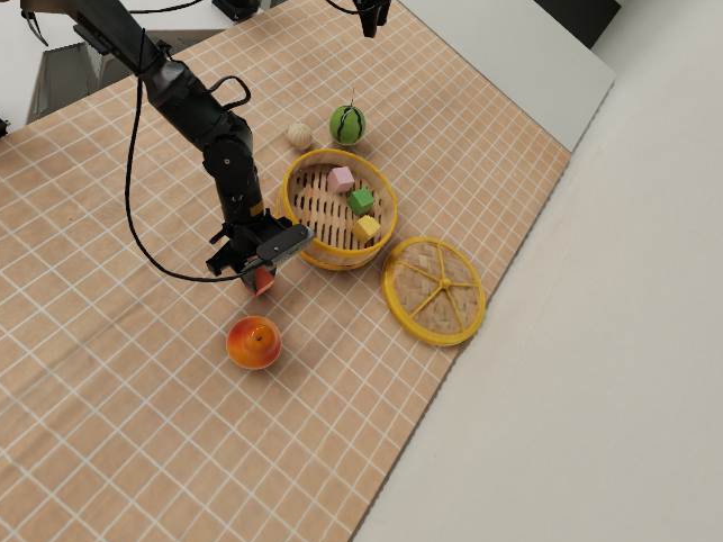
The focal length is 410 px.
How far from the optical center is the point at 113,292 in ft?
1.91

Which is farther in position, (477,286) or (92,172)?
(477,286)

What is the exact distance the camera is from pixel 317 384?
0.65 metres

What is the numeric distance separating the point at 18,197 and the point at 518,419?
0.76 metres

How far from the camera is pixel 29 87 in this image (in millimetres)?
681

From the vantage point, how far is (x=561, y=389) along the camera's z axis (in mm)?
463

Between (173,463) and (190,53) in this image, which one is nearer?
(173,463)

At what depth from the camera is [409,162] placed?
3.077ft

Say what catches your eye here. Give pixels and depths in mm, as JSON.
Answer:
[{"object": "green watermelon", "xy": [349, 120], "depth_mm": 816}, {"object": "orange pear", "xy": [247, 335], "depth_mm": 554}, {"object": "steamer lid", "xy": [424, 299], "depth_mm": 764}, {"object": "steamer basket", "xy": [321, 249], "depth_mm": 688}]

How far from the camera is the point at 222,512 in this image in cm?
52.5

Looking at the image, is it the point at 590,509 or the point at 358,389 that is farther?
the point at 358,389

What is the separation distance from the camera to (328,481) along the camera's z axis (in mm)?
593

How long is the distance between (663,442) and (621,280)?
0.864 ft

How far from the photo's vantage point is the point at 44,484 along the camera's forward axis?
46.5cm

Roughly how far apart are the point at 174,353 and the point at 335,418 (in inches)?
10.45

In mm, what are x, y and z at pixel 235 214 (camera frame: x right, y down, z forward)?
(-155, -69, 494)

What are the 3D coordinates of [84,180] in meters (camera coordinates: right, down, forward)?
(-0.445, -0.144, 0.635)

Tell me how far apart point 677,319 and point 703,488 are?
0.591 feet
